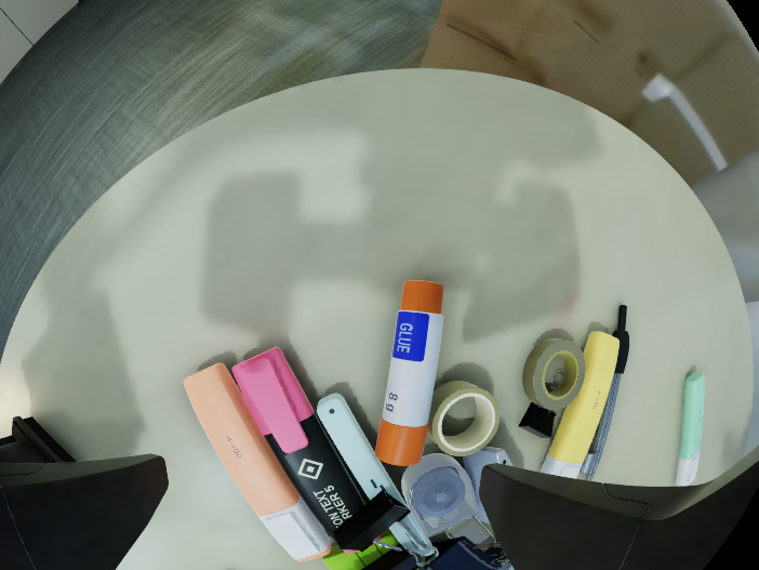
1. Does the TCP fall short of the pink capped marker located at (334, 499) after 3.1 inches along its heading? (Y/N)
N
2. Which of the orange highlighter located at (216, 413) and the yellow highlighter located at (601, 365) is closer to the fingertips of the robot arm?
the orange highlighter
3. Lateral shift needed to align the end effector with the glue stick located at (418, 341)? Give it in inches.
right: 1.4 inches
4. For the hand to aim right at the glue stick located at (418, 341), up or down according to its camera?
up
